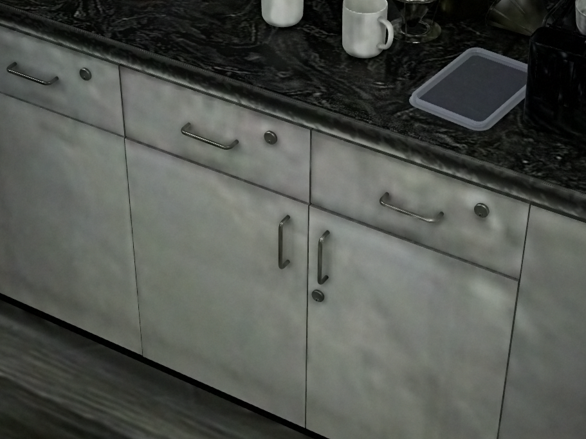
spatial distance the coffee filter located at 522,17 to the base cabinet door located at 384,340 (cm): 62
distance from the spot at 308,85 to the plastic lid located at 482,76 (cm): 30
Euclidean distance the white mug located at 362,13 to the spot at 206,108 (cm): 32
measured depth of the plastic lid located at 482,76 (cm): 230
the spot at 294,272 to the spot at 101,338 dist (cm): 73
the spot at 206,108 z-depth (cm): 237
